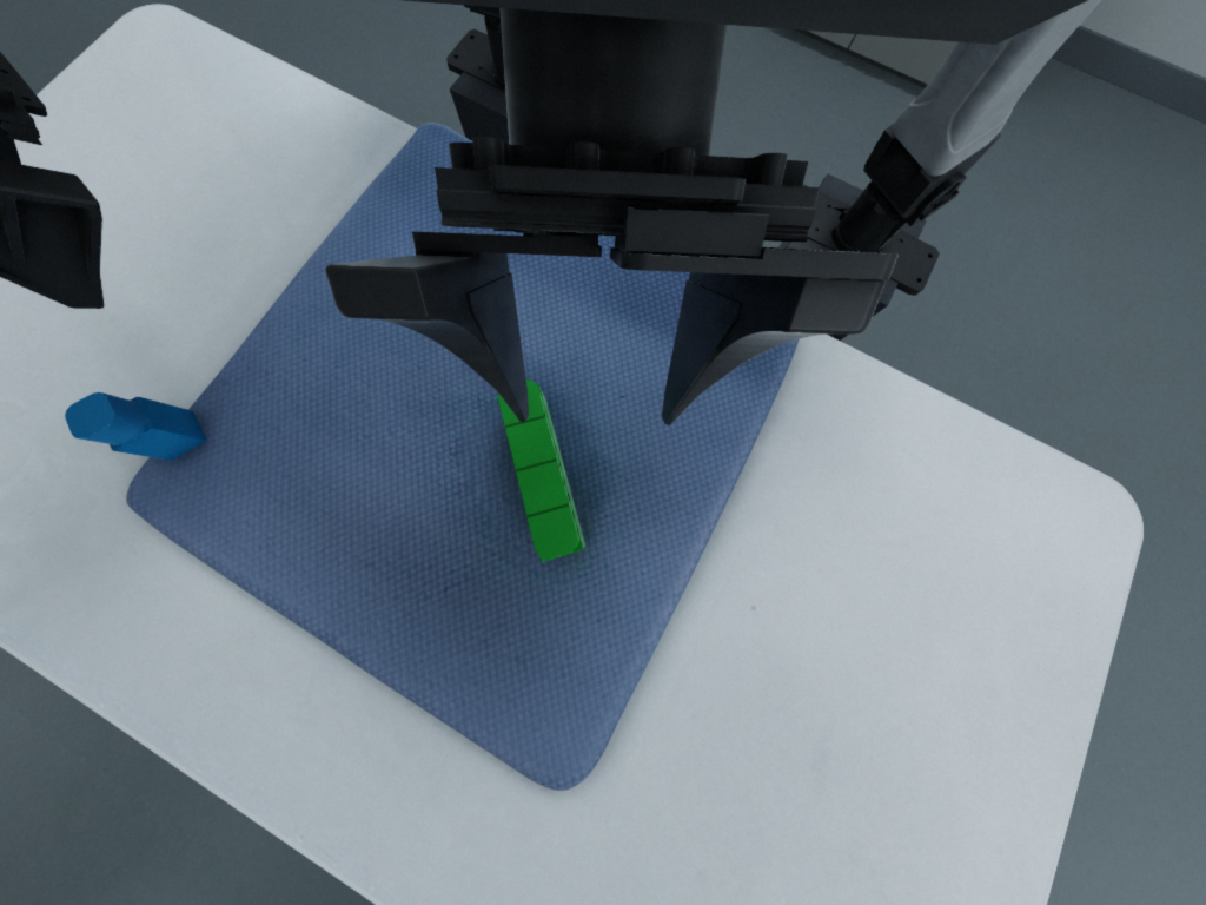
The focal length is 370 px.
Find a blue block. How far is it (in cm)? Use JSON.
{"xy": [170, 442], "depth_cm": 29.2}
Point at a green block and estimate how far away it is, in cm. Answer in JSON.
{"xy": [542, 454], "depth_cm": 25.7}
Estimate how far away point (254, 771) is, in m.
0.288
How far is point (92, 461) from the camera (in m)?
0.329
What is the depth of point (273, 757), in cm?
29.0
